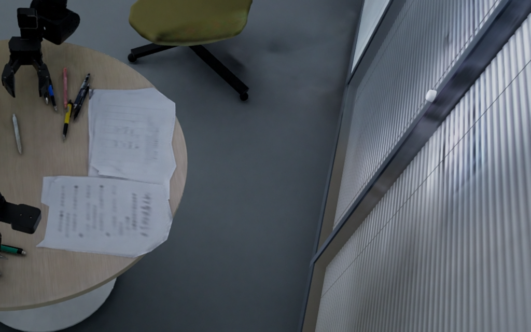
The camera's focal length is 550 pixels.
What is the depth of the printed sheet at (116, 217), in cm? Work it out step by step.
Real span ≈ 31.0 cm
Endpoints: (48, 210), (171, 223)
Span in the image = sqrt((171 - 48)^2 + (223 - 210)^2) = 124 px
Depth = focal length * real span / span in the image = 550 * 31.0 / 124 = 137.5 cm
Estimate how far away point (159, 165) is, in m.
1.547
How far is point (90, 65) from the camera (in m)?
1.698
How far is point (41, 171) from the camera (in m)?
1.454
